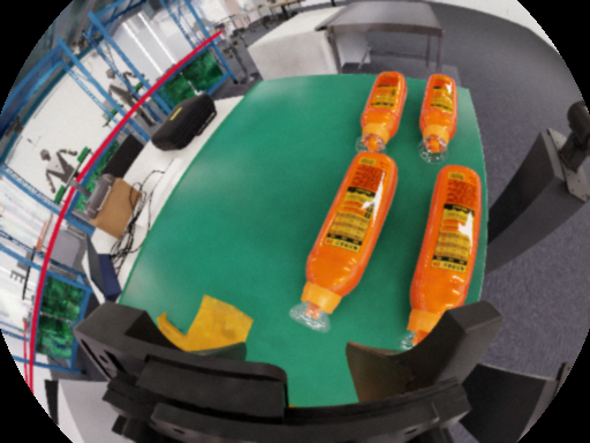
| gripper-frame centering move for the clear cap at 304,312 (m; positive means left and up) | [-0.012, -0.065] |
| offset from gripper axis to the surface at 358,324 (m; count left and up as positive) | [-0.095, -0.105] |
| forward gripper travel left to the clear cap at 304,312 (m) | 0.114 |
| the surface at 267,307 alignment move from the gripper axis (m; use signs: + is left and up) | [0.047, -0.115] |
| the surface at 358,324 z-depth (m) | 0.290 |
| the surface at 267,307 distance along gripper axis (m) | 0.181 |
